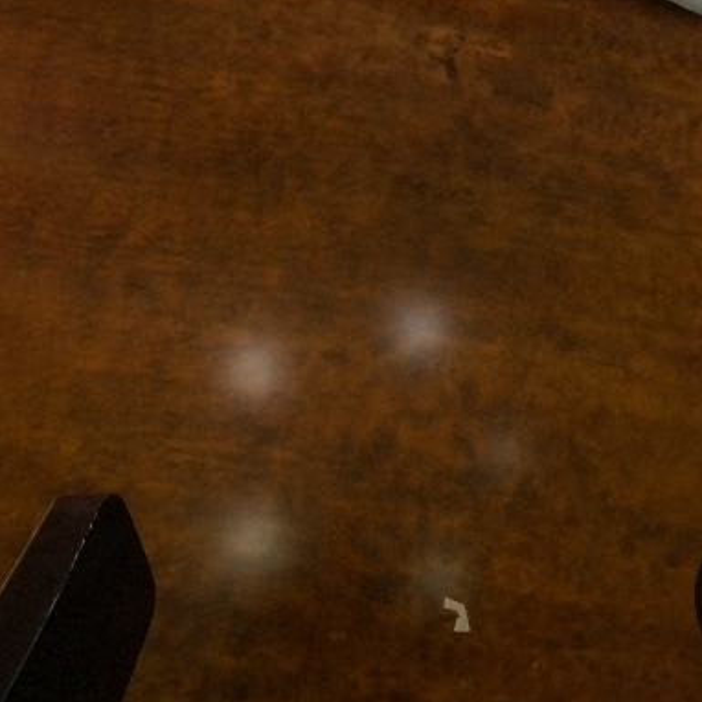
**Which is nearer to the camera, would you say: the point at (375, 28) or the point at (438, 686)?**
The point at (438, 686) is closer to the camera.

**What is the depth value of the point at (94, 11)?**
Roughly 9.4 inches.

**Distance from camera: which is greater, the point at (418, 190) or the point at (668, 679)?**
The point at (418, 190) is more distant.

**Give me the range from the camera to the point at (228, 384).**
Depth: 8.3 inches.

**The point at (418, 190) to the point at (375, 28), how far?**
approx 2.2 inches

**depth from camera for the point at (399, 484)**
The camera is 7.9 inches from the point at (399, 484).

